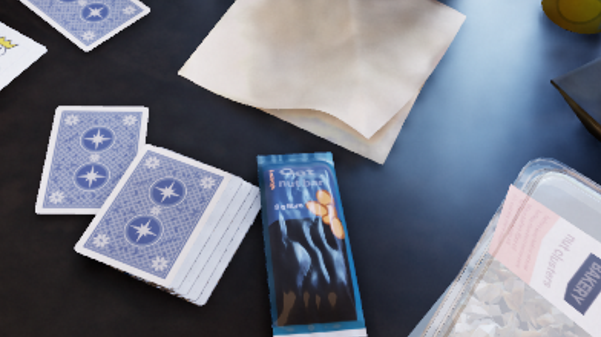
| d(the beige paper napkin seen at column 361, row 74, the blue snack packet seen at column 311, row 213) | 12.0 centimetres |
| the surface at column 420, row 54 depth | 55.9 centimetres |
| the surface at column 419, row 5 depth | 59.0 centimetres |
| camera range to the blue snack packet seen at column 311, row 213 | 46.0 centimetres |
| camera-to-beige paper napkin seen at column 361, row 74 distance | 52.8 centimetres |
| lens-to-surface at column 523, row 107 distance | 54.3 centimetres |
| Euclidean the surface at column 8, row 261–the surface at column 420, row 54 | 31.4 centimetres |
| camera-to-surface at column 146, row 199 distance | 47.0 centimetres |
